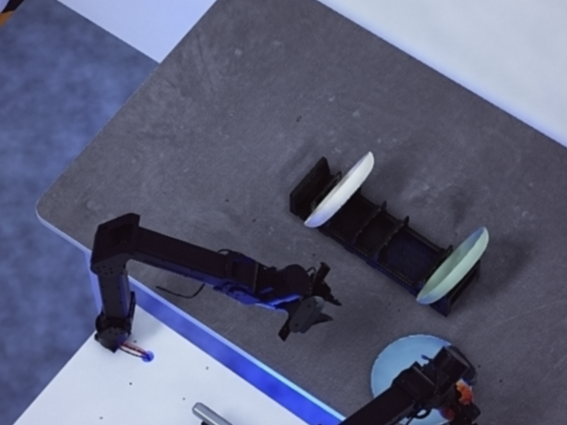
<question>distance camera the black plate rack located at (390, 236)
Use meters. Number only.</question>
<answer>4.51</answer>
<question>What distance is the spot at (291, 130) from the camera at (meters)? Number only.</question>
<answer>4.72</answer>
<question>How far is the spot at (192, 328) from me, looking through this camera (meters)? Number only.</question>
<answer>5.35</answer>
